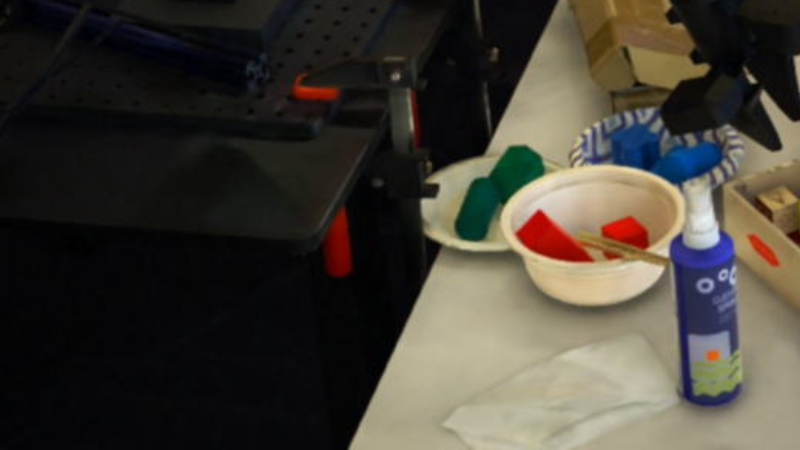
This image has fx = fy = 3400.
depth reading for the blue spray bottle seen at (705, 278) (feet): 8.6
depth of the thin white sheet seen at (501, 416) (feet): 8.8
